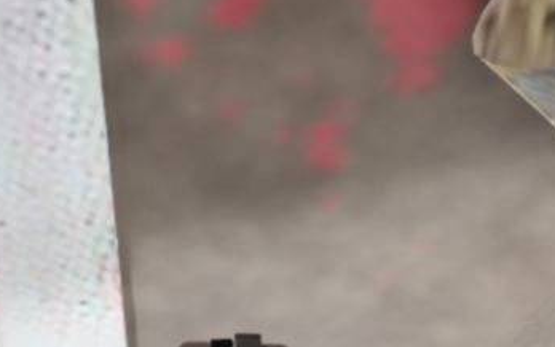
Does point (x=70, y=266) or point (x=50, y=51) sit farther from the camera?
point (x=70, y=266)
In this picture, how far from the camera is point (x=34, y=285)? Report lengths in cm.
approximately 18.5 cm
distance from camera to point (x=51, y=131)? Report lengths in cm.
approximately 16.5 cm
Work out how far point (x=48, y=113) is from point (x=34, y=285). Report lengths in cm.
approximately 3.5 cm
What distance separates point (x=48, y=113) from the camera? Report lengths in cm.
approximately 16.3 cm
How much farther than point (x=80, y=64) is point (x=112, y=293) from the camera? Report lengths in cm.
approximately 2.9 cm
Can you measure point (x=51, y=131) to point (x=50, y=51)? Report lengths in cm.
approximately 1.4 cm
